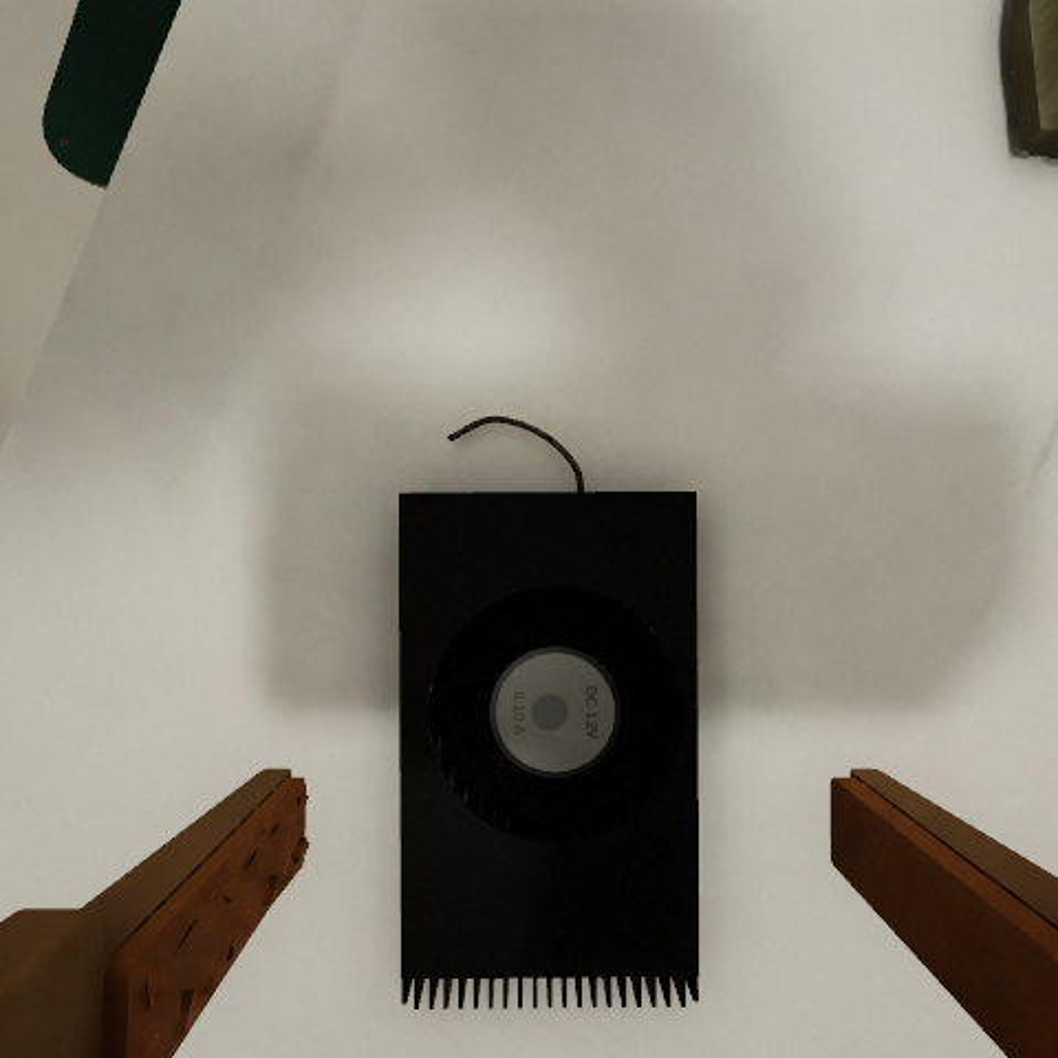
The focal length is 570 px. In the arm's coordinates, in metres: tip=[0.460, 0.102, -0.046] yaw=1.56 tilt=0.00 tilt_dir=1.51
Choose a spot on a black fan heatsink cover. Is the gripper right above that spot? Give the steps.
Black fan heatsink cover: pixel (510, 884)
Going straight down, the gripper lands at: (559, 746)
Gap right in the picture ≈ -0.009 m
Gap up in the picture ≈ -0.025 m
Picture right, in the arm's axes = (cos(yaw), sin(yaw)) = (cos(1.56), sin(1.56)) = (0.011, 1.000)
Picture up, in the arm's axes = (-sin(yaw), cos(yaw)) = (-1.000, 0.011)
Move = gap right · picture right + gap up · picture up = -0.009 · (0.011, 1.000) + (-0.025) · (-1.000, 0.011) = (0.025, -0.009) m
New position = tip + move = (0.460, 0.102) + (0.025, -0.009) = (0.485, 0.093) m
Length of the move = √(0.025² + (-0.009)²) = 0.027 m
Lined up (within 0.02 m)? 0.027 ≥ 0.02, so no
